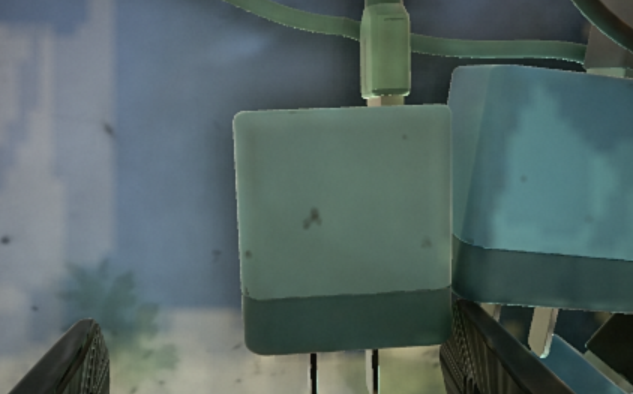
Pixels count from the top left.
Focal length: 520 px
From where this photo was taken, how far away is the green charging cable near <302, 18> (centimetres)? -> Roughly 10.5 centimetres.
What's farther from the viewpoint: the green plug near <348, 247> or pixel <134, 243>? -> Pixel <134, 243>.
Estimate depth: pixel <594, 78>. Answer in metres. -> Roughly 0.093 metres.
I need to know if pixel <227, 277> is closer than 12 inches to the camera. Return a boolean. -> True
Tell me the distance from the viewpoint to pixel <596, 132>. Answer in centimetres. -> Roughly 9.5 centimetres.
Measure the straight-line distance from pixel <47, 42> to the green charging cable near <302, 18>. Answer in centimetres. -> Roughly 5.4 centimetres.
